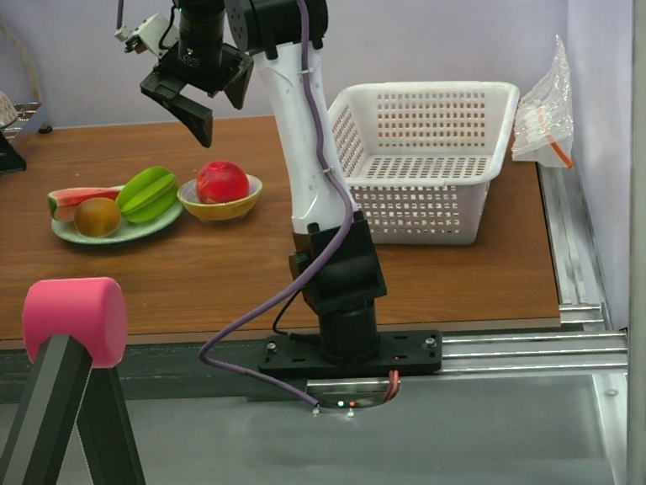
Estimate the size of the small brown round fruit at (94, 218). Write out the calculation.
Physical span ~ 6.3 cm
Opposite edges: (74, 218), (120, 218)
Span in pixels = 120 - 74 = 46 px
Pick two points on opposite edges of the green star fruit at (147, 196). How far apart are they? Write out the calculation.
Physical span ~ 6.4 cm
Opposite edges: (137, 175), (157, 216)
Span in pixels = sqrt((157 - 137)**2 + (216 - 175)**2) = 46 px
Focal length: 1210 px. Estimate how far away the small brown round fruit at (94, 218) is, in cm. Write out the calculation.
Distance = focal length * physical span / span in pixels = 1210 * 6.3 / 46 = 165.7 cm
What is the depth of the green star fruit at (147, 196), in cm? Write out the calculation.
Distance = focal length * physical span / span in pixels = 1210 * 6.4 / 46 = 168.3 cm
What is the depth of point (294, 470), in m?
1.163
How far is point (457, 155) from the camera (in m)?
1.801
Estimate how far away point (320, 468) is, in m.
1.161
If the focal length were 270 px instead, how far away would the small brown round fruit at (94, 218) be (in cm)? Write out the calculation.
Distance = focal length * physical span / span in pixels = 270 * 6.3 / 46 = 37.0 cm
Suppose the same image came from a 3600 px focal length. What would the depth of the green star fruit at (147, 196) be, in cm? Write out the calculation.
Distance = focal length * physical span / span in pixels = 3600 * 6.4 / 46 = 500.9 cm
